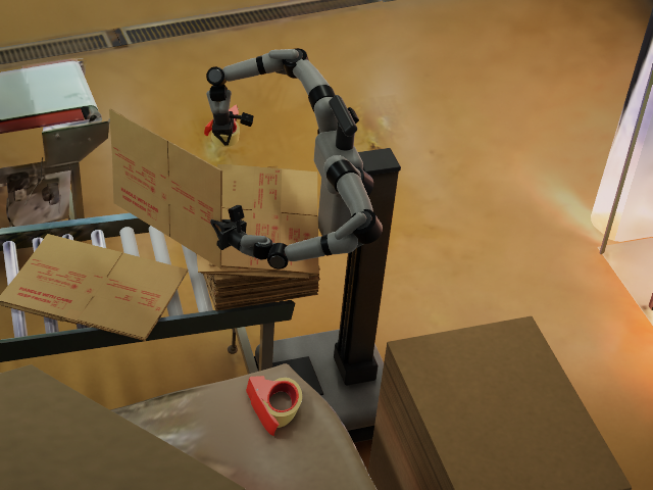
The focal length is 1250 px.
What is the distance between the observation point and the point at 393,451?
4253 millimetres

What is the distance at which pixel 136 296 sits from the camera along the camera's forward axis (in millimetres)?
4182

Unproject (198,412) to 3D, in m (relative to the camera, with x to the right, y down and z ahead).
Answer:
(-0.359, 0.471, 3.512)

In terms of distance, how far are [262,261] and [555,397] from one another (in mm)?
1046

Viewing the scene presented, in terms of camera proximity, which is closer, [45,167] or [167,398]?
[167,398]

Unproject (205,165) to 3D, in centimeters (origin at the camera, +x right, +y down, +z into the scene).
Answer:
(-37.0, -24.2, 382.3)

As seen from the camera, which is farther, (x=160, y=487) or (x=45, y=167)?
(x=45, y=167)

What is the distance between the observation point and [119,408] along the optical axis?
3503 millimetres

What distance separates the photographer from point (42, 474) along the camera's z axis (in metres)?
2.981

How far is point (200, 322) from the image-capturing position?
4.170 meters

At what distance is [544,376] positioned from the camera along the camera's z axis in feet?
13.360

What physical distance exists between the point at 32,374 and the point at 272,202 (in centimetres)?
135.4

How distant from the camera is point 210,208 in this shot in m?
3.890

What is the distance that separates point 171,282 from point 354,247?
80.7 cm

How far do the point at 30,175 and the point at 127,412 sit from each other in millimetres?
1812

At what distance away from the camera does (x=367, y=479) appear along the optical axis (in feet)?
11.032

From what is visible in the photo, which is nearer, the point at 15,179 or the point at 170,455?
the point at 170,455
